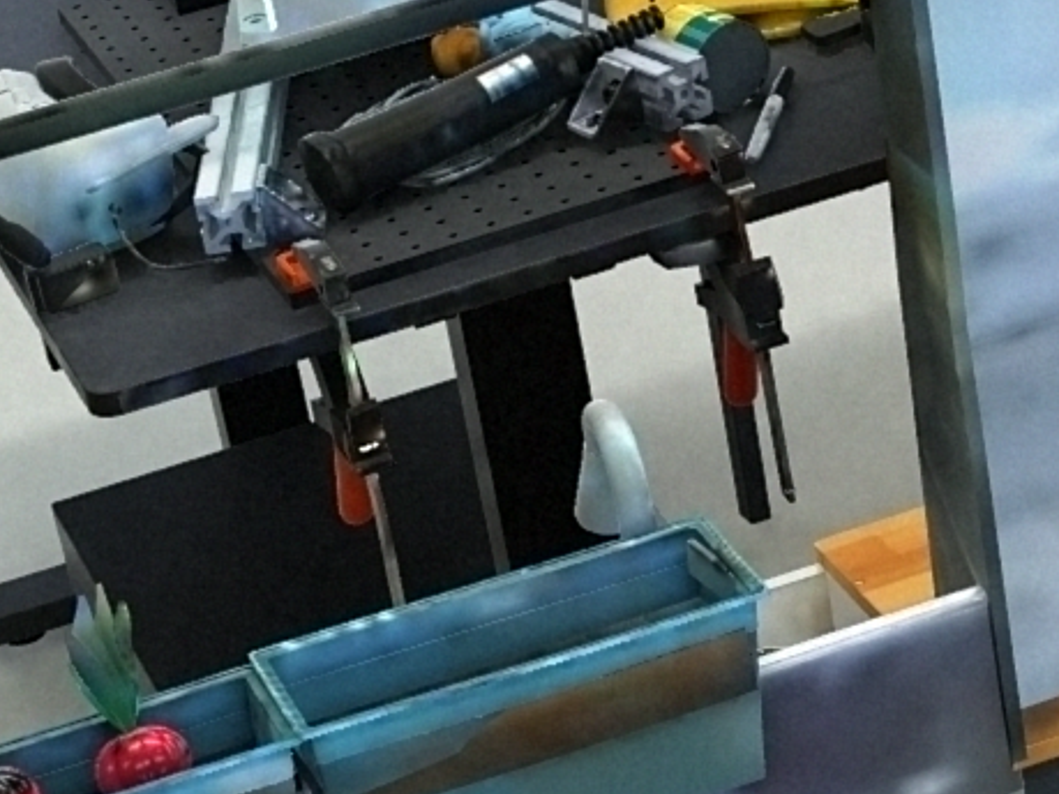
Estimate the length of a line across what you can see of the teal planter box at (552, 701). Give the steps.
Physical size: about 25.1 cm
Opposite edges: (300, 779), (756, 639)
Size in pixels = sqrt((756 - 300)^2 + (779 - 639)^2) = 477 px
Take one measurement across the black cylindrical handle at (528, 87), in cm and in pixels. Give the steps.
Physical size: about 26.2 cm
Opposite edges: (309, 183), (664, 28)
Size in pixels = sqrt((664 - 309)^2 + (183 - 28)^2) = 387 px
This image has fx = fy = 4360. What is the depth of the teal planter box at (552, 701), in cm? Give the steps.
Depth = focal length * physical size / size in pixels = 4360 * 25.1 / 477 = 229.4 cm
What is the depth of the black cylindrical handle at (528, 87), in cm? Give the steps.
Depth = focal length * physical size / size in pixels = 4360 * 26.2 / 387 = 295.2 cm
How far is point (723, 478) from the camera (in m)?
4.002
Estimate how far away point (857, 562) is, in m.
2.635
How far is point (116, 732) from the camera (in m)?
2.298
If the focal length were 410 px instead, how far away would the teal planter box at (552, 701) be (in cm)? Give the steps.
Depth = focal length * physical size / size in pixels = 410 * 25.1 / 477 = 21.6 cm
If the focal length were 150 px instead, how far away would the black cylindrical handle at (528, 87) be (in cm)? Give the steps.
Depth = focal length * physical size / size in pixels = 150 * 26.2 / 387 = 10.2 cm
